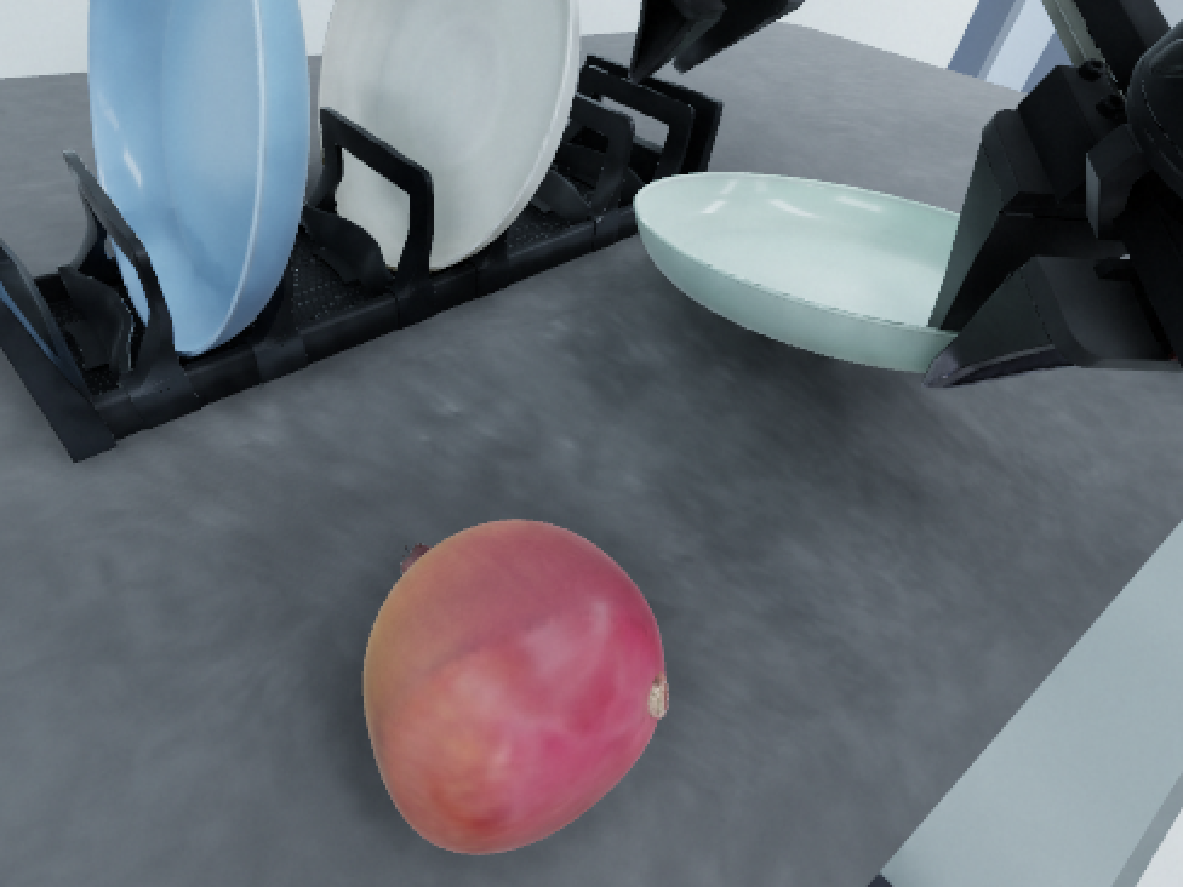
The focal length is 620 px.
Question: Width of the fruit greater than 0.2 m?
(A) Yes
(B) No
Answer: (B) No

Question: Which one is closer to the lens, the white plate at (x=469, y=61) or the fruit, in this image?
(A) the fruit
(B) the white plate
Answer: (A) the fruit

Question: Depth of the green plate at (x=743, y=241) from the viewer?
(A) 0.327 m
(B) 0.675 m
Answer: (A) 0.327 m

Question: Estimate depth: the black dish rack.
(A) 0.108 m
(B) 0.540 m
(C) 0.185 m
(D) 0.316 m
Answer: (D) 0.316 m

